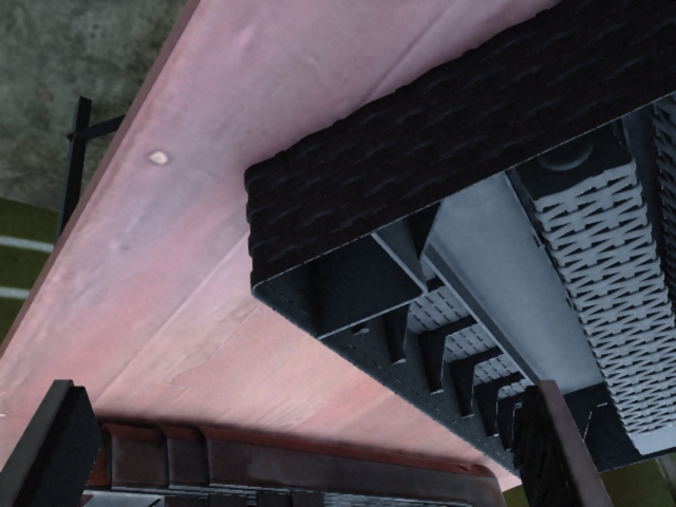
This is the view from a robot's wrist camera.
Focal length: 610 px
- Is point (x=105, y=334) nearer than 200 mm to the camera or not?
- No
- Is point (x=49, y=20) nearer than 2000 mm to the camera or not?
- Yes
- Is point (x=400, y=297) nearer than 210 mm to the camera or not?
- No
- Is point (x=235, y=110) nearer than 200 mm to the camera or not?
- No
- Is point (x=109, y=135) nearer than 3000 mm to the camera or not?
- Yes
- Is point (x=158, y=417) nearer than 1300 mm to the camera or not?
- Yes
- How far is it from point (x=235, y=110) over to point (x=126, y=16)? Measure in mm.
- 870 mm
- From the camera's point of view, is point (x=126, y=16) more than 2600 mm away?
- No
